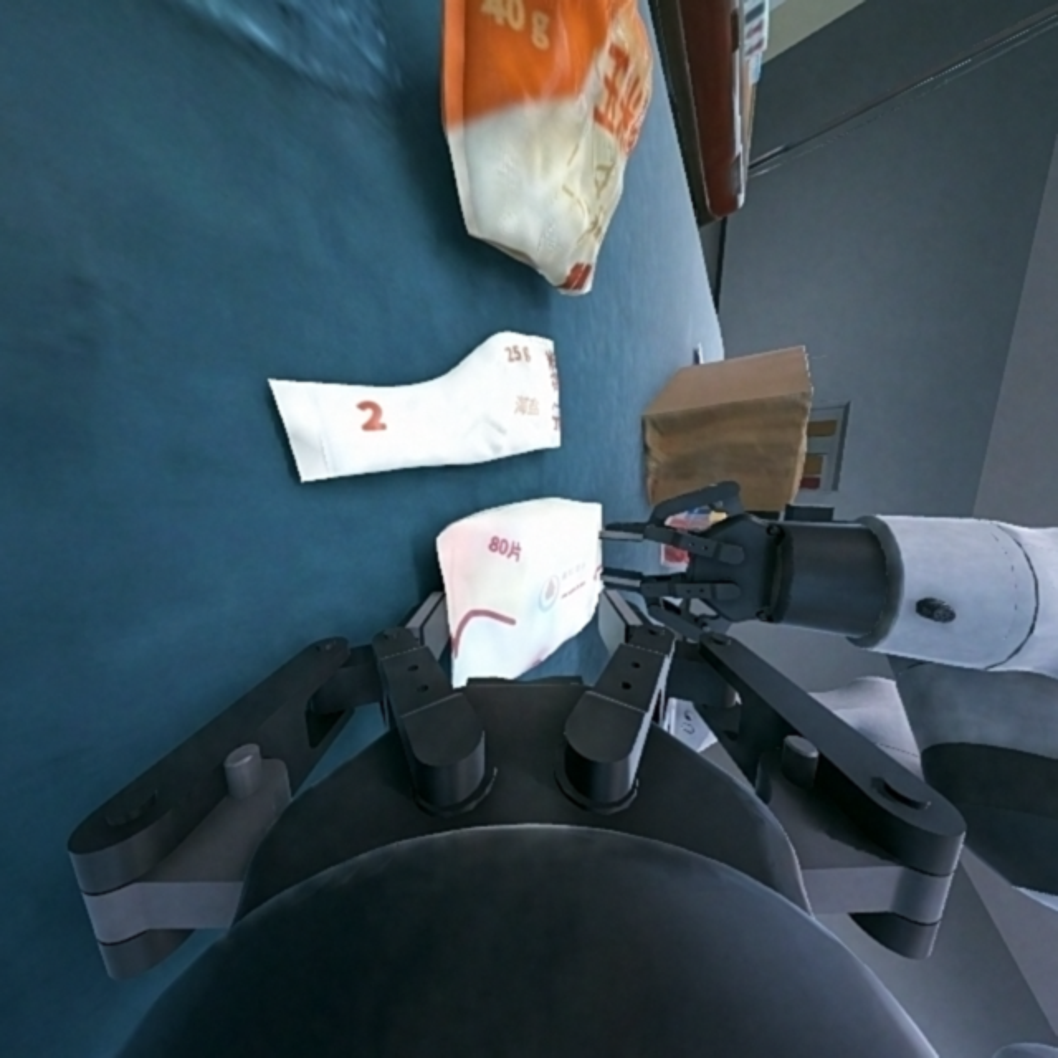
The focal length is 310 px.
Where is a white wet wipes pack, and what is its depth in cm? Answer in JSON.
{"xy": [521, 610], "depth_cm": 16.3}
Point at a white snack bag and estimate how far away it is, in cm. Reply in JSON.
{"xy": [514, 409], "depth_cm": 16.1}
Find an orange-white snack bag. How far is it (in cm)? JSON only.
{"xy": [511, 111], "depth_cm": 10.5}
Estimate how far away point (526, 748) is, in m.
0.061
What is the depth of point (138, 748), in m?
0.080
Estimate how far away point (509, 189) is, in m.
0.119
